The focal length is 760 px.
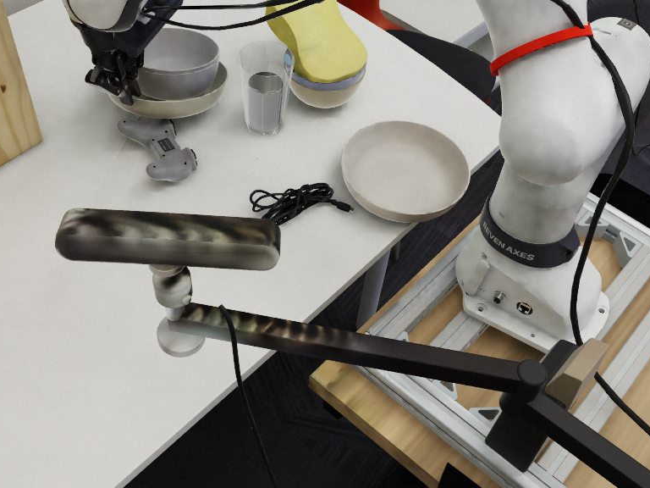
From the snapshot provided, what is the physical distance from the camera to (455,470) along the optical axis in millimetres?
937

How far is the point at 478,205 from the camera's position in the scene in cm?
227.5

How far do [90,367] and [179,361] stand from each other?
0.392ft

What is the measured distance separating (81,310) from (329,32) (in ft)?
2.08

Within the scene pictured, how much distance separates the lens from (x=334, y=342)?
67.1cm

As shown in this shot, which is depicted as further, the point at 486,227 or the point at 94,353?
the point at 94,353

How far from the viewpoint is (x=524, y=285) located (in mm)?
992

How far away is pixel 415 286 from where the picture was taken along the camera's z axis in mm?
1081

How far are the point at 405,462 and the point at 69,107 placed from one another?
0.86 meters

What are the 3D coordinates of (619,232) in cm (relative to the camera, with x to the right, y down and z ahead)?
(46.5, -1.8, 118.6)

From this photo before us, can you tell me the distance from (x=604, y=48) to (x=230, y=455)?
1.26 m

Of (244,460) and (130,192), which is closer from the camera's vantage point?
(130,192)

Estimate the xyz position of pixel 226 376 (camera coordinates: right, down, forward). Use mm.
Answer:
(-136, 184, 1052)

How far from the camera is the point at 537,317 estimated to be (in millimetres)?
1017

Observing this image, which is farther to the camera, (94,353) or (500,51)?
(94,353)

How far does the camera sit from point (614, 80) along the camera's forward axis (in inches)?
30.85

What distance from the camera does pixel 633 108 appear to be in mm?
838
